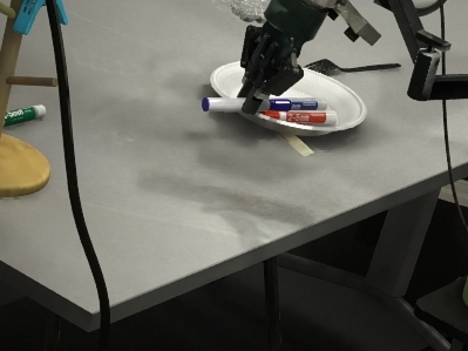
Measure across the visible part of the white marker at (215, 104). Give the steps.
Real size ≈ 5.6 cm
Edge pixels: (201, 104), (242, 104)
Size in the image = 242 - 201 = 41 px
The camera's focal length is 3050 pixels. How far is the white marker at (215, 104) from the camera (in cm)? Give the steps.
Depth = focal length × real size / size in the image = 3050 × 5.6 / 41 = 416.6 cm
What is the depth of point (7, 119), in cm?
400.9
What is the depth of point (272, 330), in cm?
503.0
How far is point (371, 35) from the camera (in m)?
4.066
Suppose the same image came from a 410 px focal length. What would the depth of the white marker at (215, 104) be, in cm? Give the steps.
Depth = focal length × real size / size in the image = 410 × 5.6 / 41 = 56.0 cm
